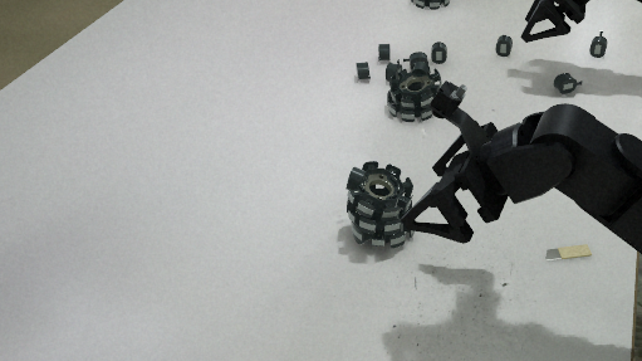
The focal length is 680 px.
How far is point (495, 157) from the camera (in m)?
0.656
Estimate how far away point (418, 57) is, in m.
1.199
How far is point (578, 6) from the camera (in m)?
1.063
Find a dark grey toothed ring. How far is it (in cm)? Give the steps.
Pixel: (373, 205)
Opposite edges: (346, 183), (412, 197)
Span in pixels = √((412 - 346)² + (197 - 183)²) = 67 px
Physical span ≈ 8.8 cm
Depth = focal length · physical span / span in pixels = 680 · 8.8 / 67 = 89.3 cm
